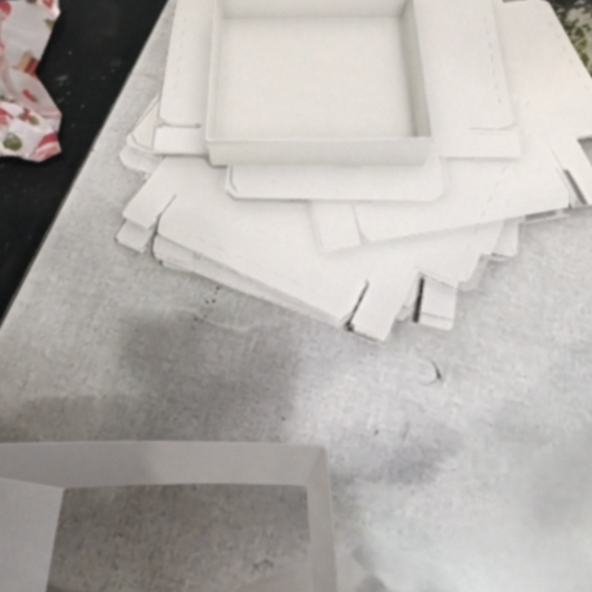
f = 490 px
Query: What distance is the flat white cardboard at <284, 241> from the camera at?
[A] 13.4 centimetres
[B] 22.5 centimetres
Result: B
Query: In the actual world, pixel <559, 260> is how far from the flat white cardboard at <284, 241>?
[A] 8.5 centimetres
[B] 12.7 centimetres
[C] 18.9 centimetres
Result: B
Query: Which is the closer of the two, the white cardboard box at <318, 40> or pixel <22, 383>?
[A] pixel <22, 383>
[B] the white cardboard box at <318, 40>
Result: A
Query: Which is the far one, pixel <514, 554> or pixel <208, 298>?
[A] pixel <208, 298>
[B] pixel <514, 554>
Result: A
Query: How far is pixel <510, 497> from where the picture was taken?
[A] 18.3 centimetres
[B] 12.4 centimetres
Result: A
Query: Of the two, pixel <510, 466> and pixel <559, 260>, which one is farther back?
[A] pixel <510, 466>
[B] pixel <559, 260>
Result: B
